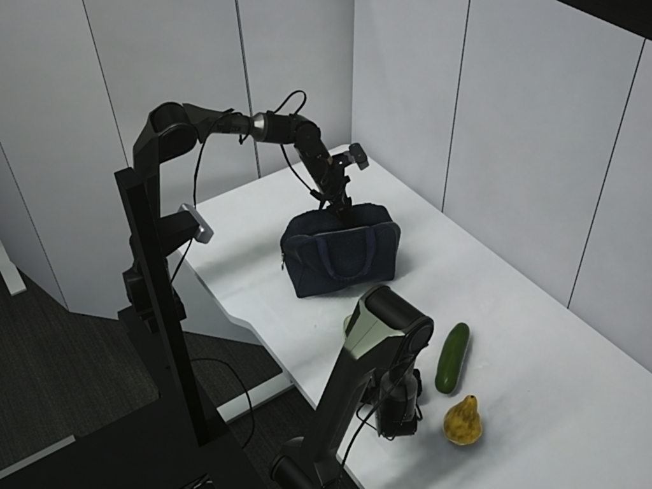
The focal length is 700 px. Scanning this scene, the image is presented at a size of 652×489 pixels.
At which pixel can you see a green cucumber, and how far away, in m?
(445,374), 1.322 m

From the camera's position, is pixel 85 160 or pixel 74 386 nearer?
pixel 85 160

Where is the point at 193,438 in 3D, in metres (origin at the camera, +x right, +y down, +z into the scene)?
(-0.247, 0.361, 1.304)

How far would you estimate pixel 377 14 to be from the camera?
5.509 feet

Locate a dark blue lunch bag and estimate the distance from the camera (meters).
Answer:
[325,255], 1.425 meters

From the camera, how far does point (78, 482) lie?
1.25 metres

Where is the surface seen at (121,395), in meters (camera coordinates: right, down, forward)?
(-0.666, 0.492, 2.282)

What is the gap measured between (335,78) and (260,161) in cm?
30.0

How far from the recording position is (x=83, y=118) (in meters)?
1.94

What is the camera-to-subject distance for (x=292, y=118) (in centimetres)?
135.8

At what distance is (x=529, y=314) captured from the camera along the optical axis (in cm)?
148.3

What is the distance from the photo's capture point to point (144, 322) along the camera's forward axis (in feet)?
4.98

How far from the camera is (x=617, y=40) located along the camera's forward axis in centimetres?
114.9

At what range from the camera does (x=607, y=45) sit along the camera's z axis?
46.03 inches

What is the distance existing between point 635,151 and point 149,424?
39.68 inches

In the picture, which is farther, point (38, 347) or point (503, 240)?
point (38, 347)

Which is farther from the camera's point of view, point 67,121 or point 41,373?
point 41,373

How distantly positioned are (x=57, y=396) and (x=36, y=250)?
51.0 centimetres

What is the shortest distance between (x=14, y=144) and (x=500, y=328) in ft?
4.90

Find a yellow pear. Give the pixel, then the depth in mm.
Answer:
(458, 423), 1222 mm
